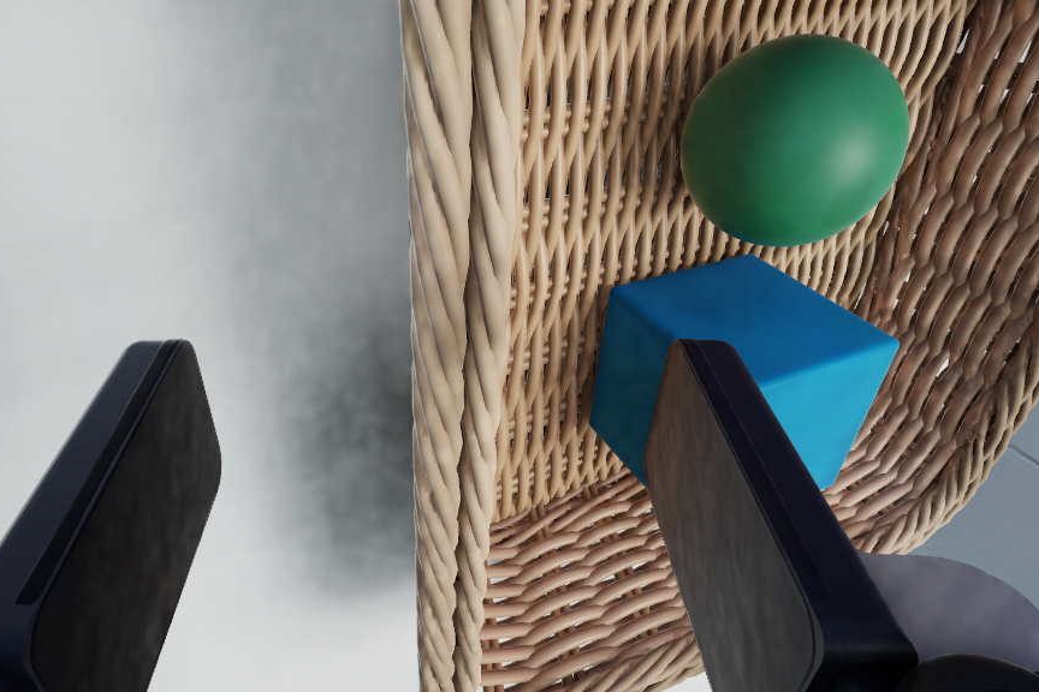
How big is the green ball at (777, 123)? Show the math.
Actual size: about 4.2 cm
Endpoints: (721, 67), (868, 213)
Size in pixels = sqrt((868 - 721)^2 + (213 - 67)^2) = 207 px
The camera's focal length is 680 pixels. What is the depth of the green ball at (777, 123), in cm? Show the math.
Depth = focal length * actual size / size in pixels = 680 * 4.2 / 207 = 13.8 cm
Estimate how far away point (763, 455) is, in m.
0.06
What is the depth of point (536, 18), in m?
0.14
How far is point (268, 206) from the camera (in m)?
0.14
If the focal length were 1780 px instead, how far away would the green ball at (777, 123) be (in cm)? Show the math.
Depth = focal length * actual size / size in pixels = 1780 * 4.2 / 207 = 36.1 cm
